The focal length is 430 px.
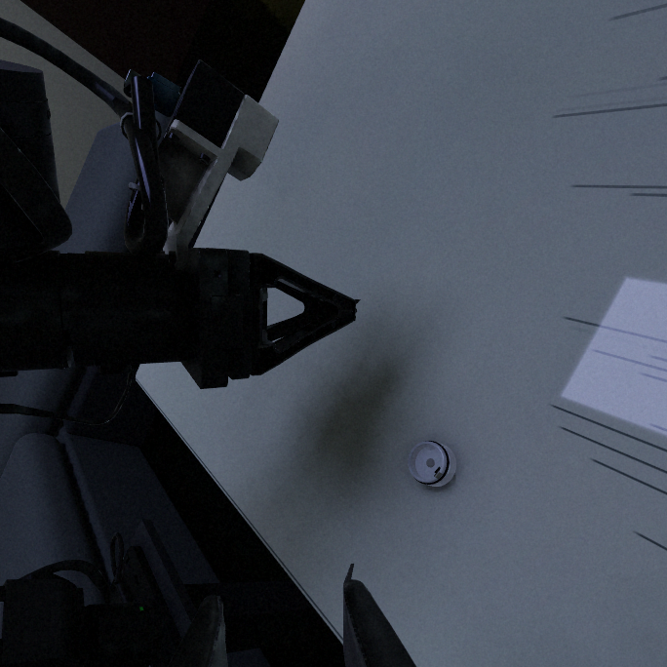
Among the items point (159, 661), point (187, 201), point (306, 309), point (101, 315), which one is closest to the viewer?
point (101, 315)

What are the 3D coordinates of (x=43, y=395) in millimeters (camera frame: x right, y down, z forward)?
(-914, 198, 1255)

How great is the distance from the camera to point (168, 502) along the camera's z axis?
1.175 m

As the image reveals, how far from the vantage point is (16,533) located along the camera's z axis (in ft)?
2.929

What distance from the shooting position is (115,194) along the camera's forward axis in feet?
4.211

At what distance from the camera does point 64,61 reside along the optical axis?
220 mm

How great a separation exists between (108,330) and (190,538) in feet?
3.478

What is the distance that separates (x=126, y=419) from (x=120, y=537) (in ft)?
3.487

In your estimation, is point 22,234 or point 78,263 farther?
point 78,263

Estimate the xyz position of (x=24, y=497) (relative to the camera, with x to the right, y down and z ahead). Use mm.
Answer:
(-750, 399, 939)

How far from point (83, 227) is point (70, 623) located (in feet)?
4.579

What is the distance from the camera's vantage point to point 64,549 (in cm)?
79.5

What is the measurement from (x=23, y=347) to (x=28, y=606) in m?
0.262

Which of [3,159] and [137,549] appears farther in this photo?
[137,549]

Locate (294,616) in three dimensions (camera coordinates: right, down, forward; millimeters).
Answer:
(-50, 351, 494)

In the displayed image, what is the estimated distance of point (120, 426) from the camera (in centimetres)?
137.3

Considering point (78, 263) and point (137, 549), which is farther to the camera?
point (137, 549)

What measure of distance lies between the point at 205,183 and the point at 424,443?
0.625 feet

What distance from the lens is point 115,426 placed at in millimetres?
1363

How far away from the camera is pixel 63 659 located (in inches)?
11.21

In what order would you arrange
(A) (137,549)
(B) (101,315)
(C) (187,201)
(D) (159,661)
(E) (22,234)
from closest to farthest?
1. (E) (22,234)
2. (B) (101,315)
3. (C) (187,201)
4. (D) (159,661)
5. (A) (137,549)

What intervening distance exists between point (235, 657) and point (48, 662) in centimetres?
60.2

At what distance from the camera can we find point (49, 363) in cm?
18.8
